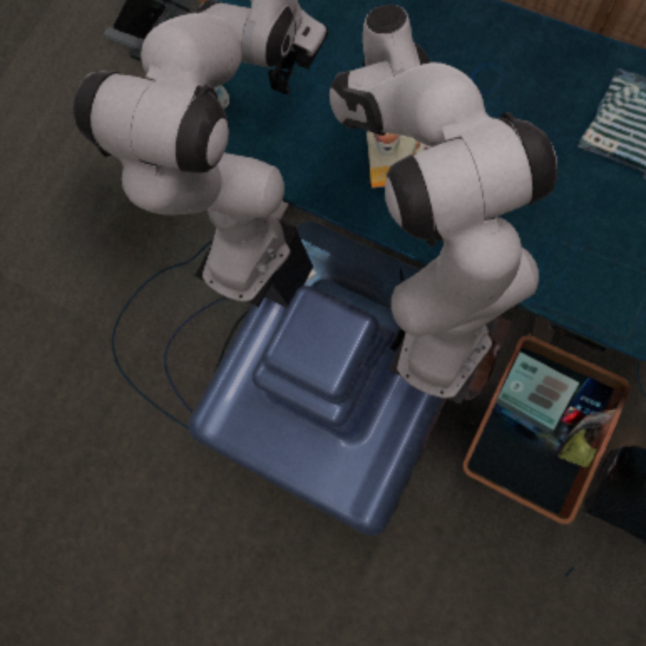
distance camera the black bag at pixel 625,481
Its depth is about 6.0 feet.
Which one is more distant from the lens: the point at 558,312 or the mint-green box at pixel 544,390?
The mint-green box at pixel 544,390, I'd say.
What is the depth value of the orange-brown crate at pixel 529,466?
6.1 feet.
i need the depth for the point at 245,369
Close to 6.1 feet.
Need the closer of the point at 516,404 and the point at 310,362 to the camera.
The closer one is the point at 310,362.
